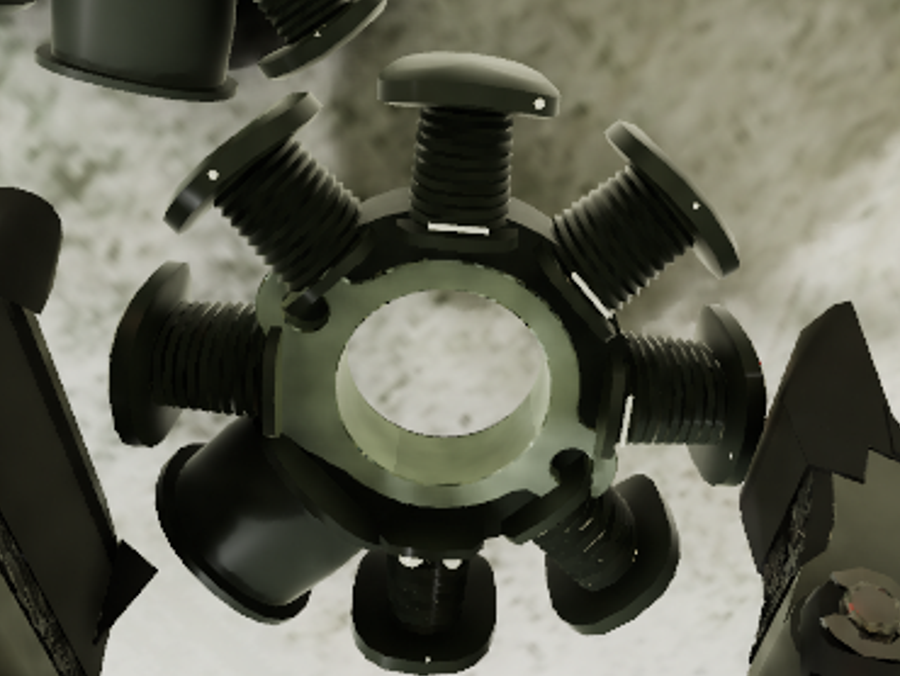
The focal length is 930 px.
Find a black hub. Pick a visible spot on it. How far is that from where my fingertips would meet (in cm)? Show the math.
Where the fingertips would meet: pixel (442, 309), depth ≈ 13.0 cm
Black hub: pixel (152, 6), depth ≈ 13.3 cm
Forward = object depth − fingertip depth = 13.3 − 13.0 = 0.3 cm
Right of the fingertips ≈ -4.2 cm
Down from the fingertips ≈ -4.4 cm
Straight-line distance = √(forward² + right² + down²) = √(0.3² + (-4.2)² + (-4.4)²) = 6.1 cm
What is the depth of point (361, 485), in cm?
13.0
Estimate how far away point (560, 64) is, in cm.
16.4
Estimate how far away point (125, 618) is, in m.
0.206
